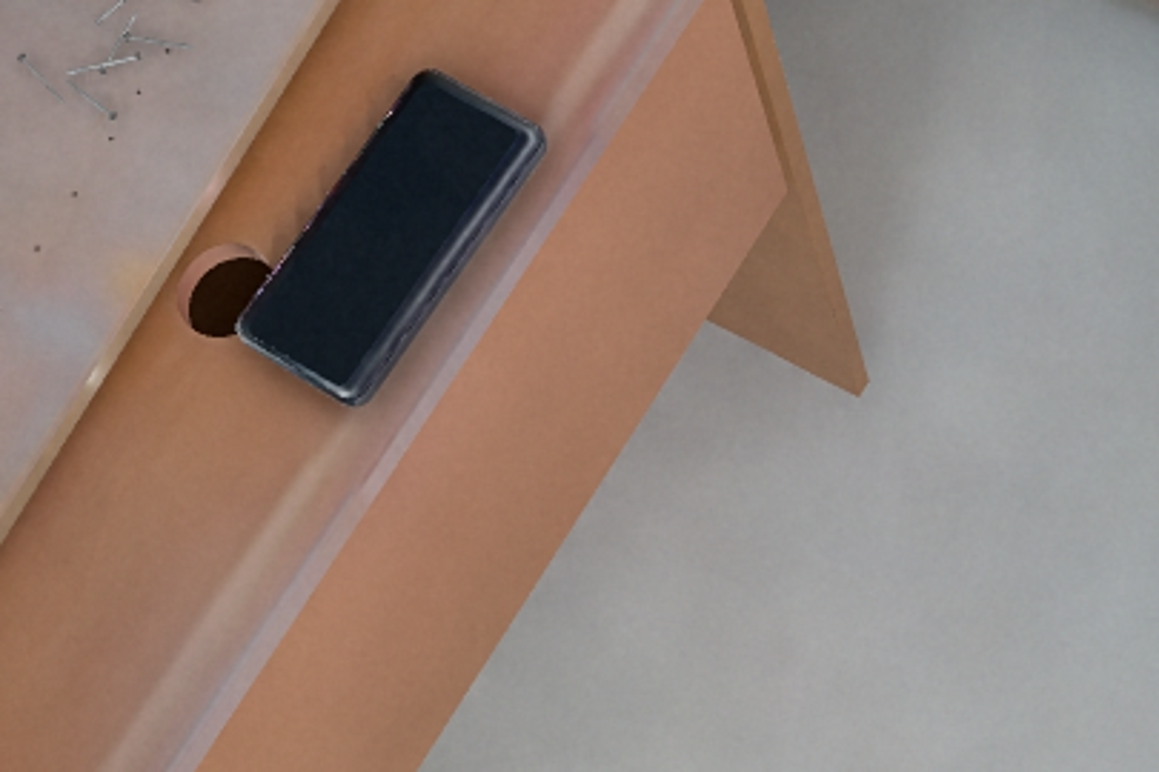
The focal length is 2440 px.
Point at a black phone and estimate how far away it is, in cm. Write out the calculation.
Position in the image: (416, 201)
Endpoints: (294, 374), (489, 100)
Apparent span = sqrt((489 - 294)^2 + (374 - 100)^2) = 336 px
True span: about 16.4 cm
Distance = focal length * true span / apparent span = 2440 * 16.4 / 336 = 119.1 cm
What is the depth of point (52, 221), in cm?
121.4
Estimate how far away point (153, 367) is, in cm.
118.9
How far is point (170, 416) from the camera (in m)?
1.179
